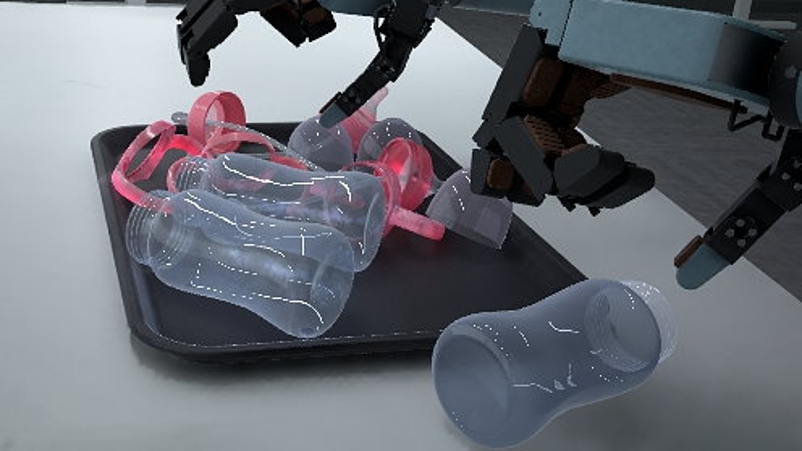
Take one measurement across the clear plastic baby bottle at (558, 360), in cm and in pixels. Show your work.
Physical size ≈ 5.7 cm
Edges: (532, 305), (580, 405)
Size in pixels = √((580 − 532)² + (405 − 305)²) = 111 px
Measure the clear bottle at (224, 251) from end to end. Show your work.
Physical size ≈ 15.2 cm
Edges: (127, 219), (349, 293)
Size in pixels = √((349 − 127)² + (293 − 219)²) = 234 px
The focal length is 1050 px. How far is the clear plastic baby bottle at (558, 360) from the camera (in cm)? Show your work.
Depth = focal length × physical size ÷ size in pixels = 1050 × 5.7 ÷ 111 = 53.9 cm
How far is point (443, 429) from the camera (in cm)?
56.3
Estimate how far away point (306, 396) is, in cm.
58.5
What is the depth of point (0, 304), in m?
0.665
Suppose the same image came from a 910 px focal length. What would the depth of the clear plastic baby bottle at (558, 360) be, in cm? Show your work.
Depth = focal length × physical size ÷ size in pixels = 910 × 5.7 ÷ 111 = 46.7 cm
